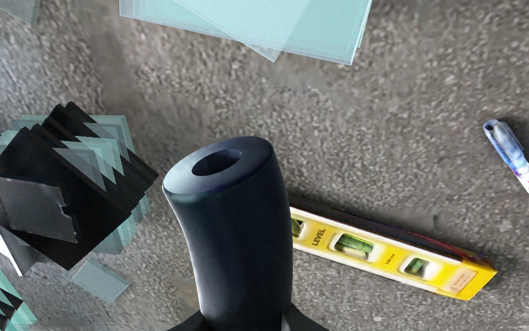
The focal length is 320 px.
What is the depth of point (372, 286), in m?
0.32
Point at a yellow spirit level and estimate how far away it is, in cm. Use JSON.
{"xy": [429, 261], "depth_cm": 28.5}
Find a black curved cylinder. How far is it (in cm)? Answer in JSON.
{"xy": [224, 219], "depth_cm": 9.3}
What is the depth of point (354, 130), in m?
0.24
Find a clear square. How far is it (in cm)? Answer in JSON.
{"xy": [90, 166], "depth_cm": 22.1}
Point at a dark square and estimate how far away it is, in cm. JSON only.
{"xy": [26, 146], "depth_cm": 21.3}
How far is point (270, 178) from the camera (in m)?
0.10
